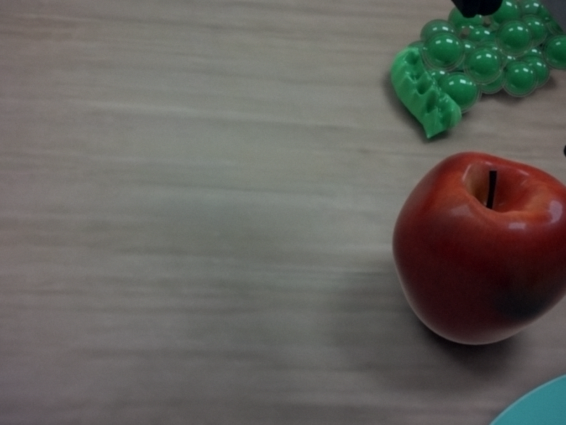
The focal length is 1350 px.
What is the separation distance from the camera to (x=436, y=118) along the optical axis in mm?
646

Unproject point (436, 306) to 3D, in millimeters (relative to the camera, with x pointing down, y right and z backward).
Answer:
(37, 60, -527)

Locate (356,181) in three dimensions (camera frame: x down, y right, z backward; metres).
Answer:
(-0.014, 0.034, -0.620)

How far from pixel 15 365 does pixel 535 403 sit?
19.9 cm

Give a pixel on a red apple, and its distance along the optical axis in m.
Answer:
(503, 245), 0.504 m

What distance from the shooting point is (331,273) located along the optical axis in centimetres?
57.3

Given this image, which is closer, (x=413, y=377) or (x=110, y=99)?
(x=413, y=377)

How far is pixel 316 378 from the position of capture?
529 millimetres

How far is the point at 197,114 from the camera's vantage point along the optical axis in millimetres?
638

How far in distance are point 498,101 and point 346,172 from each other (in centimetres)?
10.7

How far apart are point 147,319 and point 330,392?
78mm

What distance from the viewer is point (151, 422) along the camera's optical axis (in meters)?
0.50

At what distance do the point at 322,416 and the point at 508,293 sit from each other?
0.278 feet

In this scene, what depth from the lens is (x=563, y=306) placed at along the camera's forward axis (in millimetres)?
581

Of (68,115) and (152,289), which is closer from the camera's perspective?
(152,289)

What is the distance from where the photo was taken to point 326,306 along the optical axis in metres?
0.56

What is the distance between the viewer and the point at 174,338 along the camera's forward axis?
0.53 meters
